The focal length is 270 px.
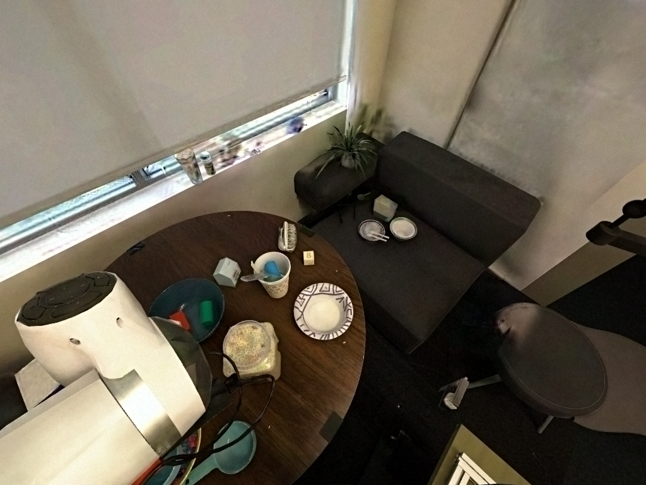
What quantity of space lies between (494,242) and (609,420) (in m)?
0.873

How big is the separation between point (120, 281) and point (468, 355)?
6.337 ft

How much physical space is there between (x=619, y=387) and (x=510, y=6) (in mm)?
1744

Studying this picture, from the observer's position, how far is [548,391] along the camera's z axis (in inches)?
46.05

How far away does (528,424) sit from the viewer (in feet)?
4.854

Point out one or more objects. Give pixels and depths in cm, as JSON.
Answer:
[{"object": "white patterned paper bowl", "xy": [324, 307], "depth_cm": 71.6}, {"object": "chair", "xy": [609, 369], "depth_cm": 123.7}, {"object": "green plant", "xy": [346, 157], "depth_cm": 173.7}]

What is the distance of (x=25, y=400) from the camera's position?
576 millimetres

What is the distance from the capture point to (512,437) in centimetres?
144.1

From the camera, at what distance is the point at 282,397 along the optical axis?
0.592 metres

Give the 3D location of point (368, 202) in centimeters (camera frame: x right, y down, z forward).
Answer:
(33.2, -29.1, 194.2)

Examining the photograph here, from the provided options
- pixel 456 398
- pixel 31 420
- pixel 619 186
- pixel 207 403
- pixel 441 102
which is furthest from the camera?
pixel 441 102

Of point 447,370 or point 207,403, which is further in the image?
point 447,370

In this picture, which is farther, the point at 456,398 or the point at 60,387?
the point at 456,398

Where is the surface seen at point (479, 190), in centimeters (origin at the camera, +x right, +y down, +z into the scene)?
(86.4, -28.8, 148.1)

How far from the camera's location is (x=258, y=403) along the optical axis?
584 mm

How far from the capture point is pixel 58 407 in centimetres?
19.4

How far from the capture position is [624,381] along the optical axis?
3.944 feet

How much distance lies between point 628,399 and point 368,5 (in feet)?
7.201
